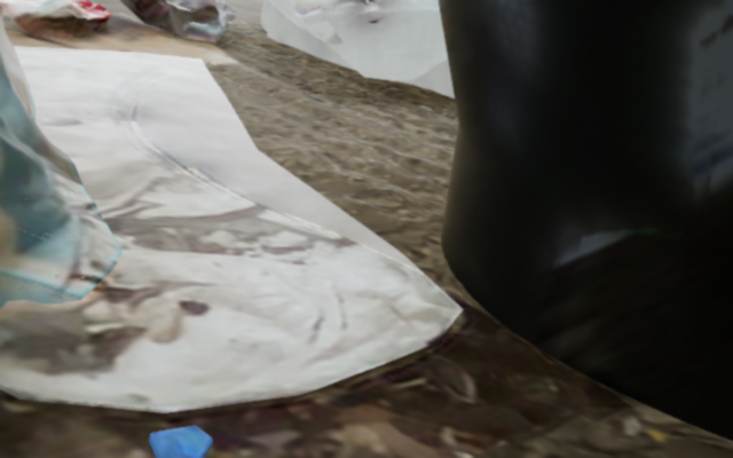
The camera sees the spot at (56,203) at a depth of 0.369 m.
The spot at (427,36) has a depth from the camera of 0.828 m.
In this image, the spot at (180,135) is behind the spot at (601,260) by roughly 0.246 m.
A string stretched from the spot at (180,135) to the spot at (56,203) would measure 0.231 m.
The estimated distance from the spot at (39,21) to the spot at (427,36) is 0.369 m.
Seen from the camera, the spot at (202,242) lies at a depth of 0.425 m.
